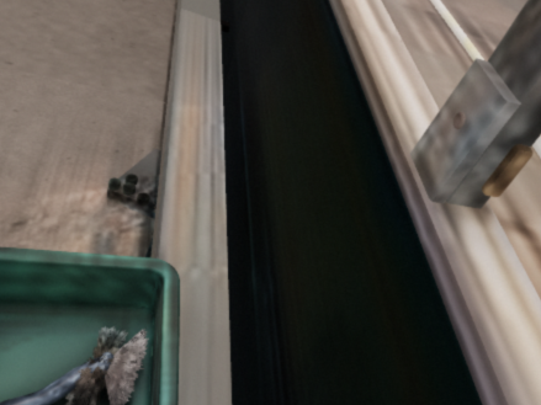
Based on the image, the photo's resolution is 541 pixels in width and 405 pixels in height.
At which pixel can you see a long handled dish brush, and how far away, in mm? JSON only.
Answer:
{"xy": [112, 362], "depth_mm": 507}

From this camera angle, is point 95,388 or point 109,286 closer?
point 95,388

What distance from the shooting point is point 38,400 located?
0.48 metres

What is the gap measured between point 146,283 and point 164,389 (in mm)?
136

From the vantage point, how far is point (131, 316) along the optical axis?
23.11 inches

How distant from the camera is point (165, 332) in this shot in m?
0.50

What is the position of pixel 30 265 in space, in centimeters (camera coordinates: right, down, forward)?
(-22.6, 6.1, 52.2)

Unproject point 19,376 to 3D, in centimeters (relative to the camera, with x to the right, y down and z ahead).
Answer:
(-23.2, 16.4, 51.4)

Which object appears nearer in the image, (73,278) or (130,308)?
(73,278)

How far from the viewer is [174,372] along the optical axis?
47.3cm

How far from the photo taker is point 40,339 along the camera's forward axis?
54.5 centimetres

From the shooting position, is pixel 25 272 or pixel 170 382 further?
pixel 25 272

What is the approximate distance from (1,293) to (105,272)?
10.1 cm

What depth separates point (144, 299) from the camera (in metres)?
0.58

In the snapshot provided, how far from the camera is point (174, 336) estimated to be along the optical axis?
0.50m

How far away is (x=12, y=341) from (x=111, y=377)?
4.41 inches

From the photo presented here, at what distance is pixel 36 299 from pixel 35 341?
4.4 cm

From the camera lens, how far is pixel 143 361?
554 mm
